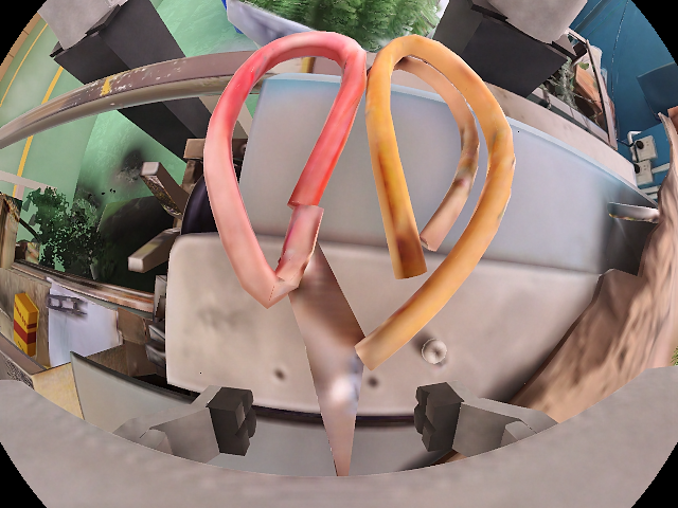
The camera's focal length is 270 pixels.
The point at column 390, row 3 lies at roughly 35.1 cm from the camera.
The nearer to the camera, of the point at column 227, row 103 and the point at column 586, row 167, is the point at column 227, row 103.
In camera coordinates, the point at column 431, row 443 has a depth of 6.3 cm.
By my estimate, the point at column 204, row 193 is 10.9 cm from the camera.
By my estimate, the point at column 374, row 91 is 8.1 cm from the camera.
Measured point to point, the point at column 431, row 443 and the point at column 227, row 103 are 13.2 cm apart.
From where the picture was taken, the point at column 150, row 48 is about 30.1 cm away.
